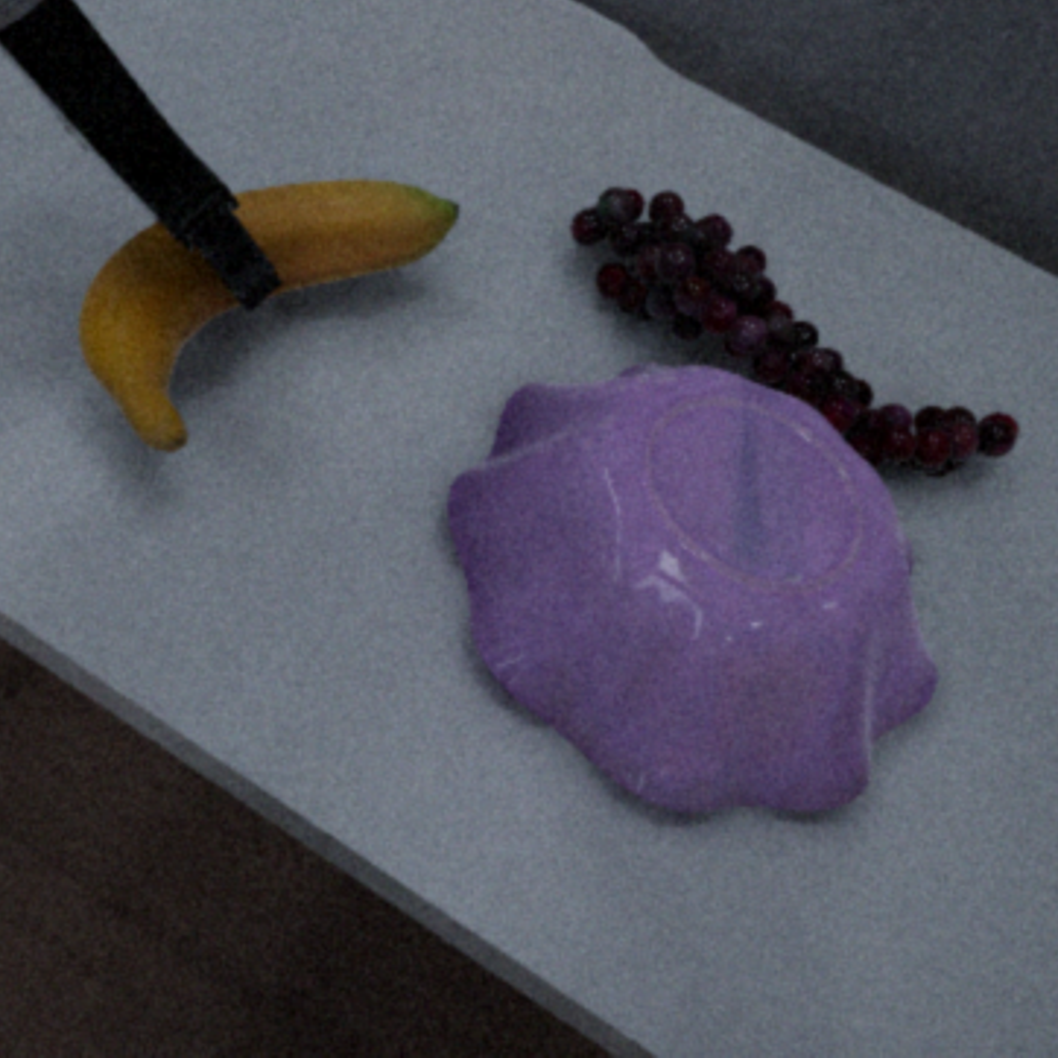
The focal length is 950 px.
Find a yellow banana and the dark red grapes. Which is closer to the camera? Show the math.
Yellow banana: pixel (156, 314), depth ≈ 36.3 cm
Dark red grapes: pixel (694, 299), depth ≈ 45.0 cm
Comparison: 36.3 < 45.0
Answer: yellow banana
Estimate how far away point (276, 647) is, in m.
0.348
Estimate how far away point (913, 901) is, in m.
0.353
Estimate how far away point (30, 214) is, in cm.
44.4
